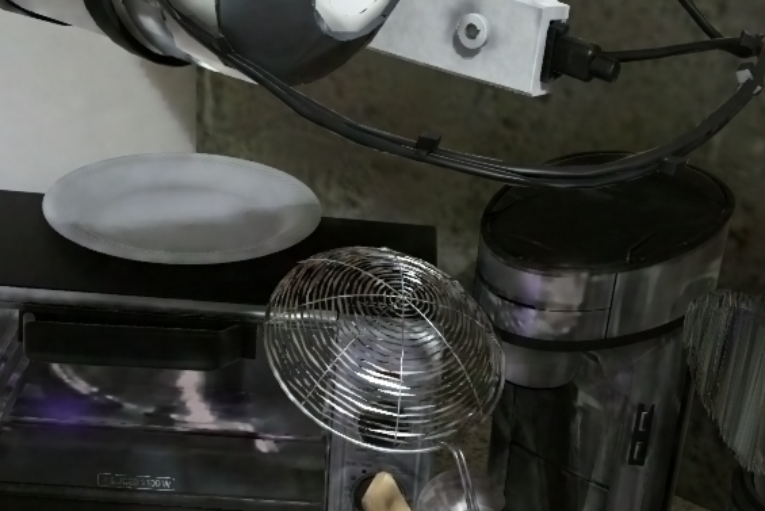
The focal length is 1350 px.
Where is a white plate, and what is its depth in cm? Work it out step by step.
Position in the image: (199, 213)
Edges: (42, 208), (320, 208)
Size in the image = 320 - 42 = 278 px
Physical size ≈ 21.9 cm
Distance from the camera = focal length × physical size / size in the image = 1350 × 21.9 / 278 = 106.3 cm
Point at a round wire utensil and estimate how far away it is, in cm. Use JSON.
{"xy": [454, 292], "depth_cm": 85.1}
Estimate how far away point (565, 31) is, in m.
0.540
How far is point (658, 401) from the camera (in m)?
1.002
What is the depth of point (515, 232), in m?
0.920
